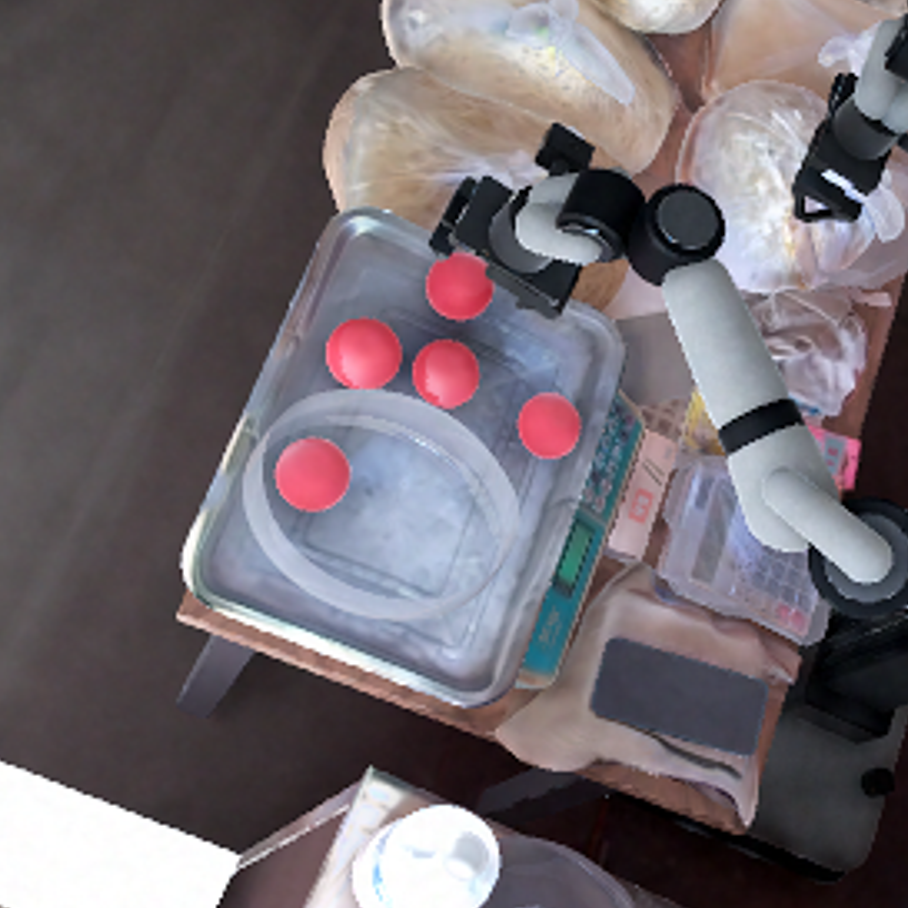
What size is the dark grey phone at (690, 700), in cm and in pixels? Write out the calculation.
True span: about 15.6 cm
Endpoints: (599, 673), (761, 721)
Apparent span = sqrt((761 - 599)^2 + (721 - 673)^2) = 169 px
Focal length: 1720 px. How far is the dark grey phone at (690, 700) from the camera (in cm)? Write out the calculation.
Depth = focal length * true span / apparent span = 1720 * 15.6 / 169 = 158.8 cm
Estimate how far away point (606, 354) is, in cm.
157.4
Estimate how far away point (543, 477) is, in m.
1.530
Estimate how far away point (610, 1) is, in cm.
176.1
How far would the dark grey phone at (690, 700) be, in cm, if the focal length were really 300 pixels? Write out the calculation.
Depth = focal length * true span / apparent span = 300 * 15.6 / 169 = 27.7 cm
